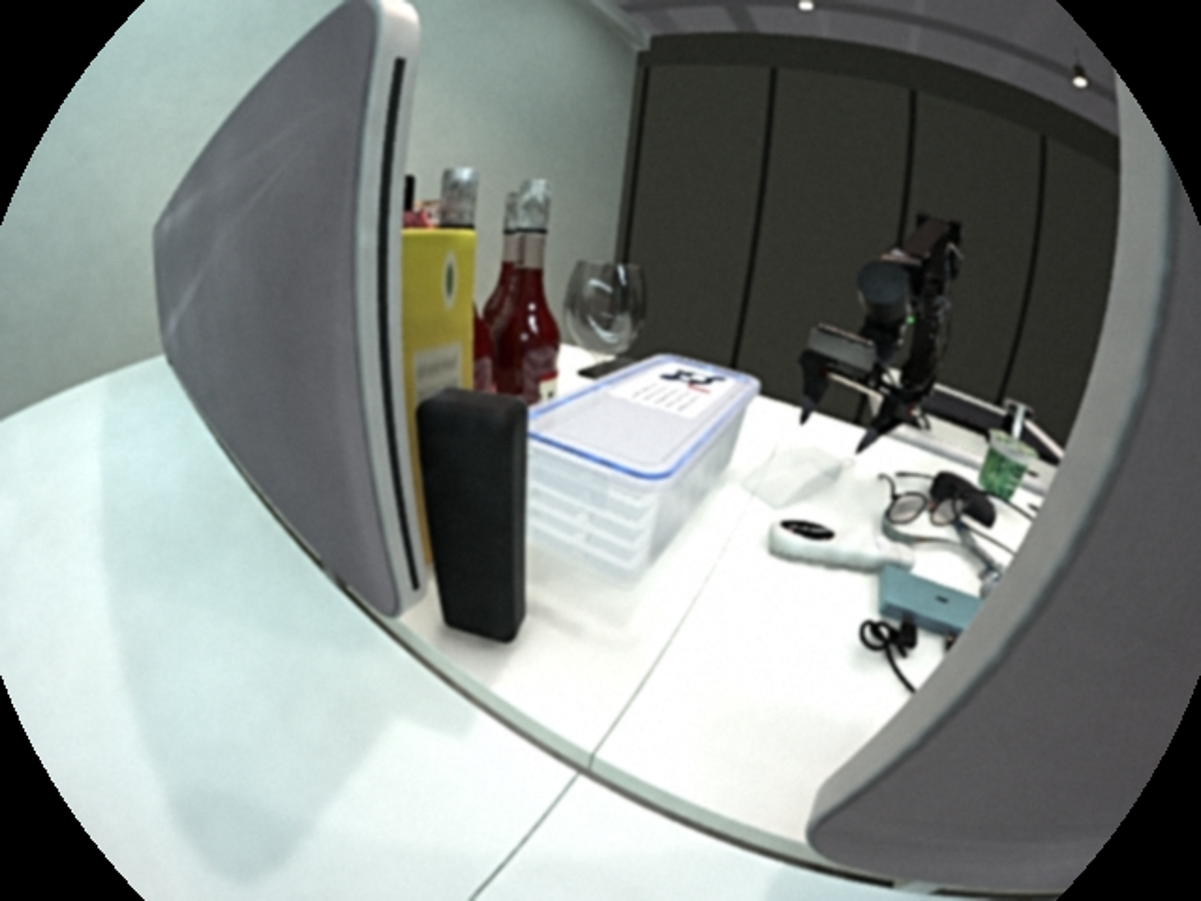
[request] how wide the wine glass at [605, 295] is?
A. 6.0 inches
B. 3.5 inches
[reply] B.
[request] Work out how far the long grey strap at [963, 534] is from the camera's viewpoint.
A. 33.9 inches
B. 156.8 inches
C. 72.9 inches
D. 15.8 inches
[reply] D.
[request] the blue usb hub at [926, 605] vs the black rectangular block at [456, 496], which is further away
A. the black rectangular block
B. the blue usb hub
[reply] B.
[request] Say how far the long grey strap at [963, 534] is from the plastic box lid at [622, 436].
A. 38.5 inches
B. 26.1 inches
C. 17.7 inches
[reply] C.
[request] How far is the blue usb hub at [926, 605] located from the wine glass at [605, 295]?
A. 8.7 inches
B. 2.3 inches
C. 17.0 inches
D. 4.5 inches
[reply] C.
